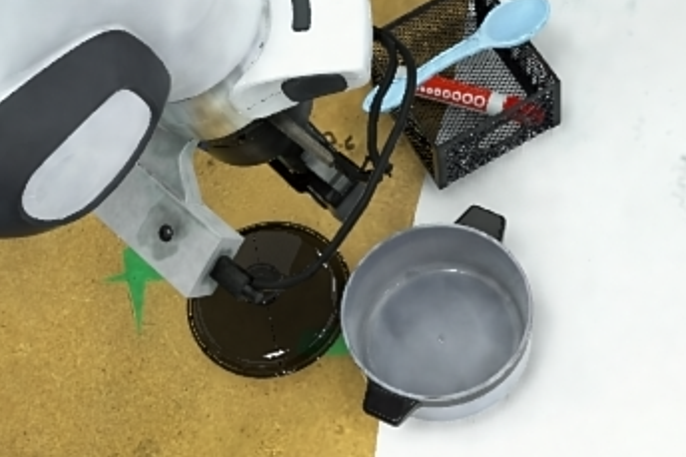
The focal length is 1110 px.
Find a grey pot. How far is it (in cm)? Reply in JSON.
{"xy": [433, 364], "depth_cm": 76.5}
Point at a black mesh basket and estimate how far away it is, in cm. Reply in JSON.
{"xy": [435, 164], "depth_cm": 78.4}
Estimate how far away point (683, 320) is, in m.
0.74
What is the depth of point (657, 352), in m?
0.74
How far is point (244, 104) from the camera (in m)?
0.54
